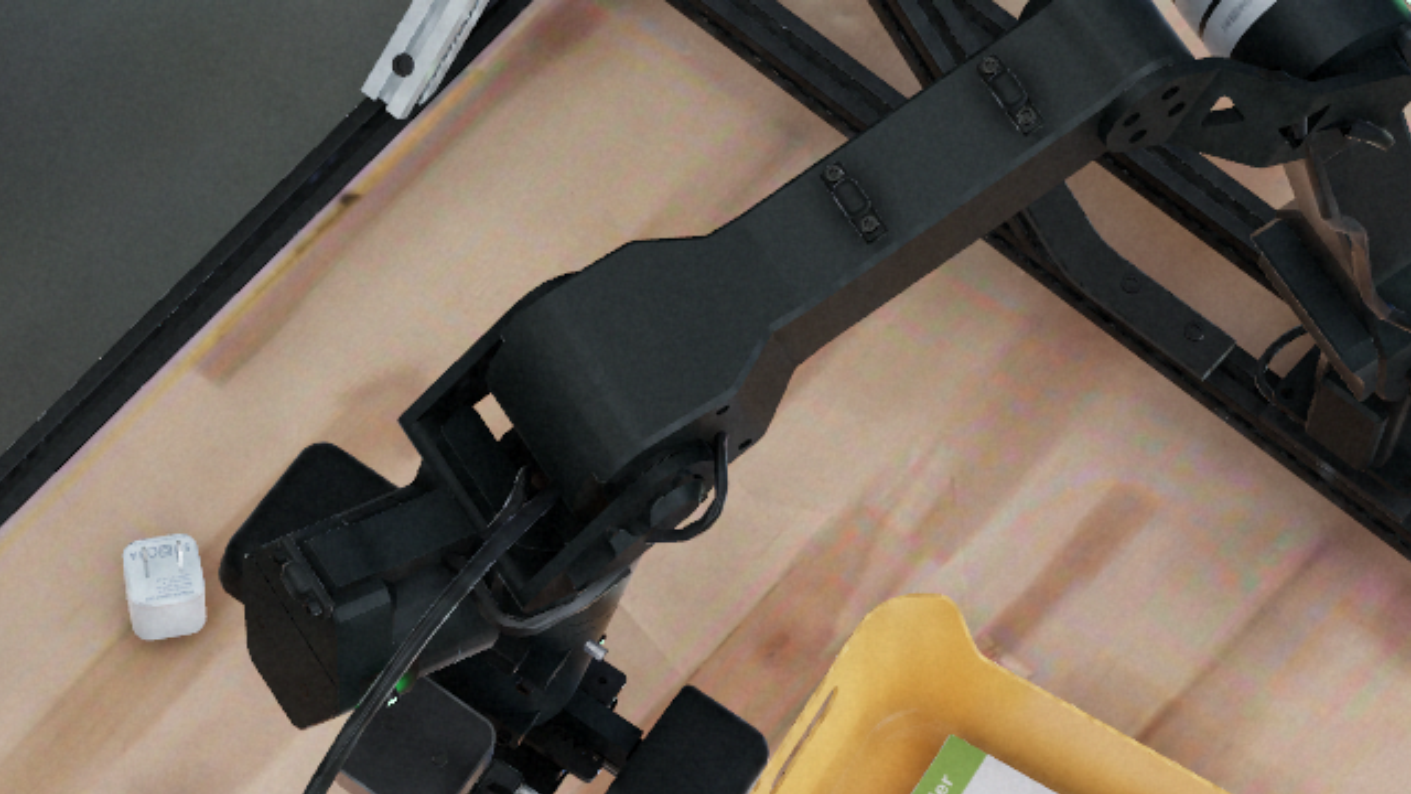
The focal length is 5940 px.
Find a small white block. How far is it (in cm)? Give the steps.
Location: (179, 609)
Edge pixels: (156, 536), (173, 637)
Size in pixels = sqrt((173 - 156)^2 + (637 - 536)^2) = 102 px
Physical size ≈ 4.0 cm
Depth = focal length * physical size / size in pixels = 5940 * 4.0 / 102 = 232.9 cm
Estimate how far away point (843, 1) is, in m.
2.310
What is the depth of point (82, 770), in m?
2.175
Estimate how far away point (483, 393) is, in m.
1.851
